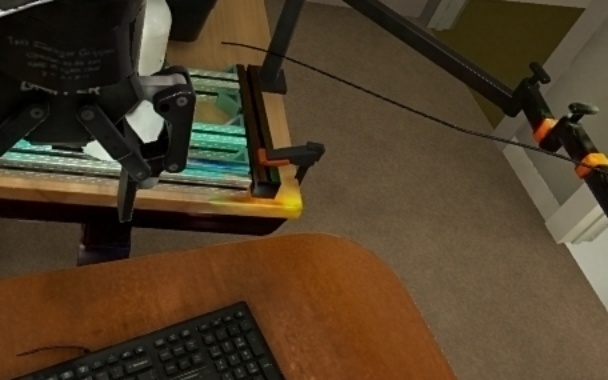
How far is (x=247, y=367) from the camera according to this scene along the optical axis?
837mm

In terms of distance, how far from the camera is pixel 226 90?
1.092m

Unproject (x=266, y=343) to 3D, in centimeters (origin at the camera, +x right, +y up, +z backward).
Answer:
(-5.3, -21.0, -87.3)

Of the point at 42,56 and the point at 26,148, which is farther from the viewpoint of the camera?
the point at 26,148

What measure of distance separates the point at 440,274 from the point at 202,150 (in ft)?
4.365

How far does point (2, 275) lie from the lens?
5.379ft

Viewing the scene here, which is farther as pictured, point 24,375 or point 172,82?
point 24,375

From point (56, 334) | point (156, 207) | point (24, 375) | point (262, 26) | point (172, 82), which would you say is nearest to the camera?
point (172, 82)

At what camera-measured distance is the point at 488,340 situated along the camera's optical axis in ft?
6.657

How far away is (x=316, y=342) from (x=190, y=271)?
0.210m

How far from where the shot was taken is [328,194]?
2.223 m

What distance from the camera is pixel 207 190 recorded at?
0.967 metres

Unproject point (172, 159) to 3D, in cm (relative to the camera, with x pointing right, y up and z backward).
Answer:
(-7.6, 1.8, -36.5)

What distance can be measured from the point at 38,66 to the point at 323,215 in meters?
1.889

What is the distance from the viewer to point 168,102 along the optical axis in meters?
0.336

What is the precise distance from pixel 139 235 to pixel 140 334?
1062 millimetres

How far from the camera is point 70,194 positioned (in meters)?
0.897

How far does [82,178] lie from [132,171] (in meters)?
0.583

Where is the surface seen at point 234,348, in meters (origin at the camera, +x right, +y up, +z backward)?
(-0.094, -0.213, -0.850)

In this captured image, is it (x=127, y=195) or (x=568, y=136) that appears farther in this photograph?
(x=568, y=136)

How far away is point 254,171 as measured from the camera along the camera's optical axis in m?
0.994

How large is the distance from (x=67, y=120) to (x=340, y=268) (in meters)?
0.738

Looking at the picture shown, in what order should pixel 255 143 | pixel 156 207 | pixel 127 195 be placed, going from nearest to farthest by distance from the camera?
pixel 127 195, pixel 156 207, pixel 255 143
